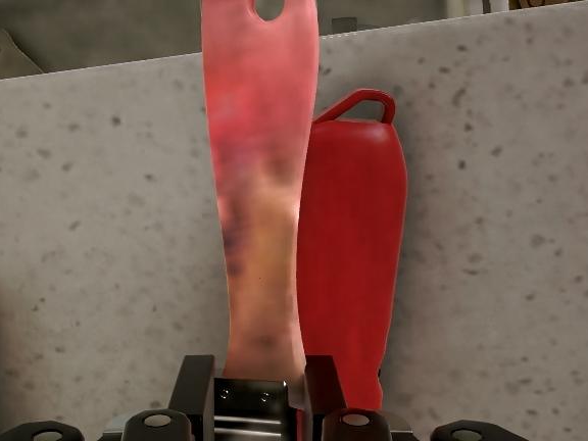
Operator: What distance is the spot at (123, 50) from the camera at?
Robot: approx. 408 millimetres
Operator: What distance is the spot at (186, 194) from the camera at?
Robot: approx. 251 millimetres
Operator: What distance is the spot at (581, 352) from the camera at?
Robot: approx. 244 millimetres
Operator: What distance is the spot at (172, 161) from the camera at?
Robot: approx. 249 millimetres
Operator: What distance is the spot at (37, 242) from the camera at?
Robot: approx. 260 millimetres
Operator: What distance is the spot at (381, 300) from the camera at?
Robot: approx. 228 millimetres
